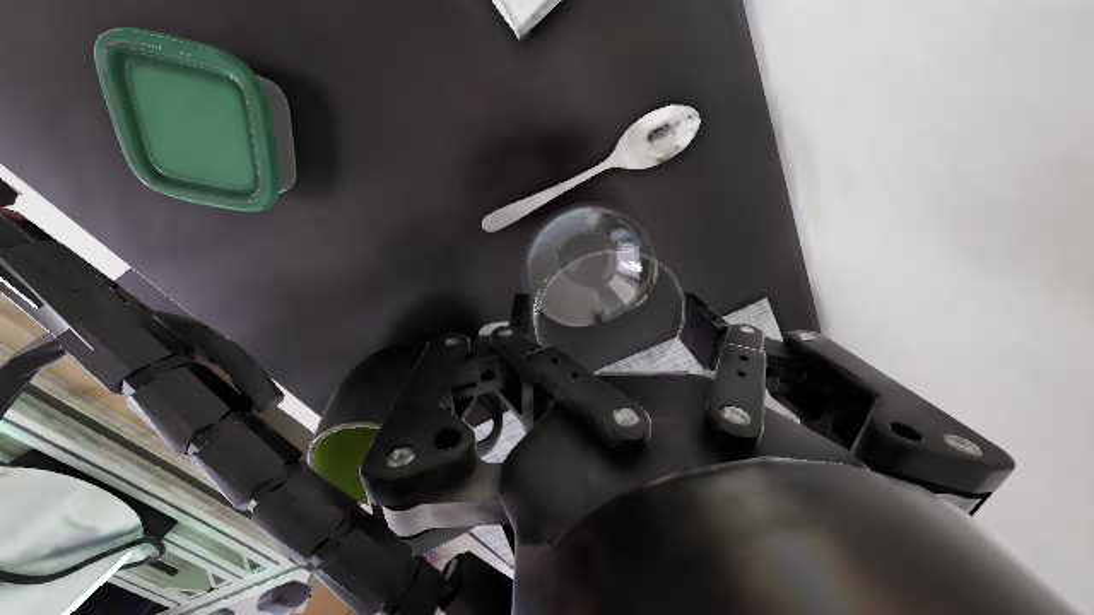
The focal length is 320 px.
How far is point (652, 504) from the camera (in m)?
0.040
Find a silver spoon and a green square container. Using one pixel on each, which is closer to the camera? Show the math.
Silver spoon: pixel (677, 128), depth ≈ 22.9 cm
Green square container: pixel (197, 99), depth ≈ 19.1 cm
Compare the depths: 19.1 < 22.9
Closer: green square container
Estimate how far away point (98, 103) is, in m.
0.220
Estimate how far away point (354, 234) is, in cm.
26.5
